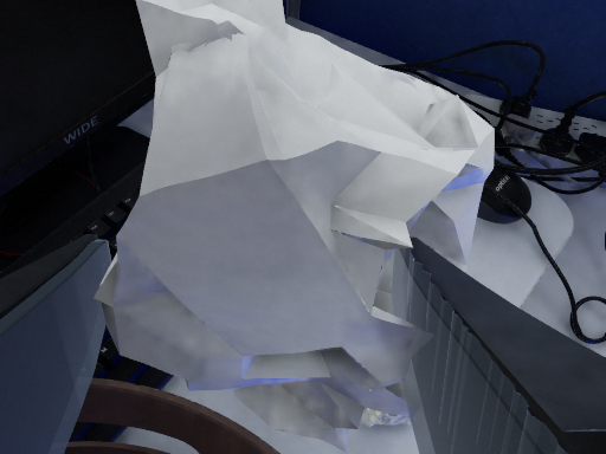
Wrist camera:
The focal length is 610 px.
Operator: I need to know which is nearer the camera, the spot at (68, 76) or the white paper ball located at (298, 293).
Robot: The white paper ball located at (298, 293)
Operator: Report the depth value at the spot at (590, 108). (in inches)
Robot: 29.6 in
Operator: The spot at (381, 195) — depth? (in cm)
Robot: 7.7 cm
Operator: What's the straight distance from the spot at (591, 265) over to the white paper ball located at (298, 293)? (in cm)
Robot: 63.0 cm
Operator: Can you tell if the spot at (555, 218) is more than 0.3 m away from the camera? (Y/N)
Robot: Y
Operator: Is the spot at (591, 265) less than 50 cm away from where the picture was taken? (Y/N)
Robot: N
